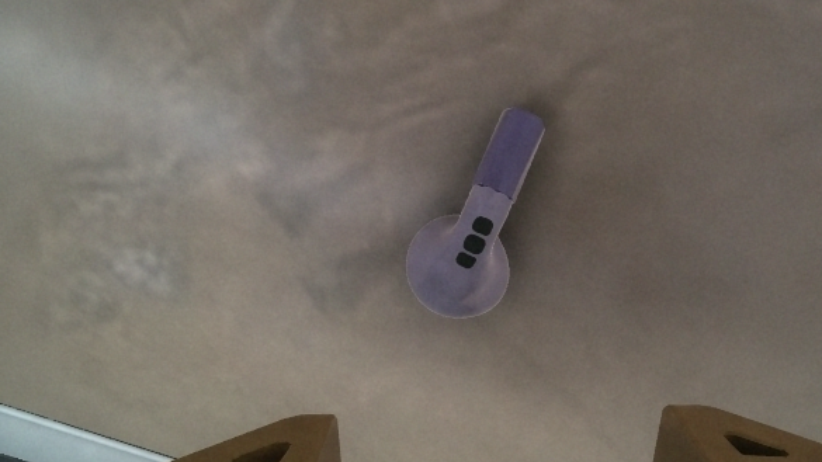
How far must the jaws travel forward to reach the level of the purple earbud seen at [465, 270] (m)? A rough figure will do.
Around 0.03 m to go.

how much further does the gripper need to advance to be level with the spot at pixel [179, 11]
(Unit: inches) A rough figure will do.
About 2 in along the axis.

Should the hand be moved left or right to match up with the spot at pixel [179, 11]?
Looks like left.

